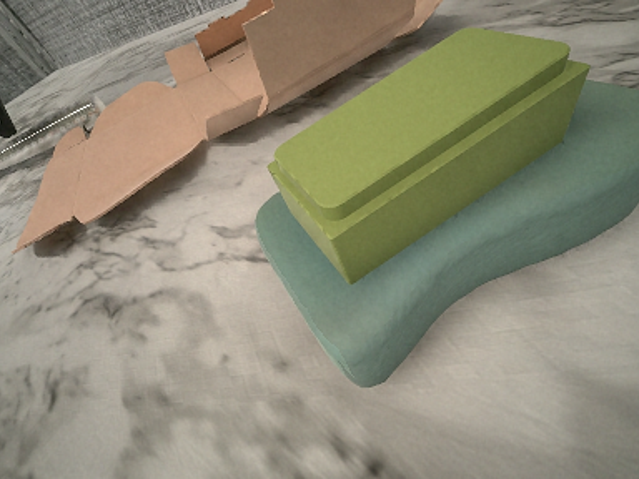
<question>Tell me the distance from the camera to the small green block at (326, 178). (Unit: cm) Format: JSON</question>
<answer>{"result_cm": 6.2}</answer>
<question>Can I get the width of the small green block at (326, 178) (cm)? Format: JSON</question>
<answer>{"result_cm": 3.7}</answer>
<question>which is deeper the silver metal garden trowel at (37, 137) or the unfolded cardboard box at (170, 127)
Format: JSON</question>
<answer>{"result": "silver metal garden trowel"}</answer>
